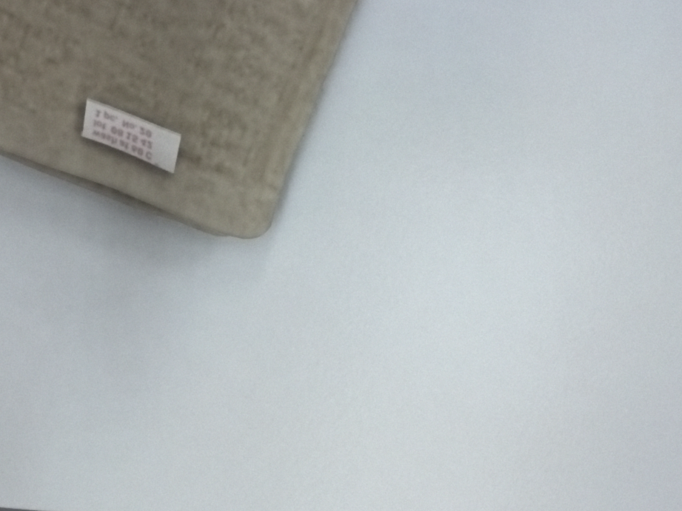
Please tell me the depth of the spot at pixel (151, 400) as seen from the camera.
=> 29.1 centimetres
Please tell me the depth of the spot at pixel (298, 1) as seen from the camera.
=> 27.4 centimetres
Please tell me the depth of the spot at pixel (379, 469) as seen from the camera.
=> 33.2 centimetres
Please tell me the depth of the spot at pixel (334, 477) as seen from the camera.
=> 32.5 centimetres
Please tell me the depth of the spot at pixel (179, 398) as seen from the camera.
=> 29.5 centimetres
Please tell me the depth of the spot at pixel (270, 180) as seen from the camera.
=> 27.7 centimetres
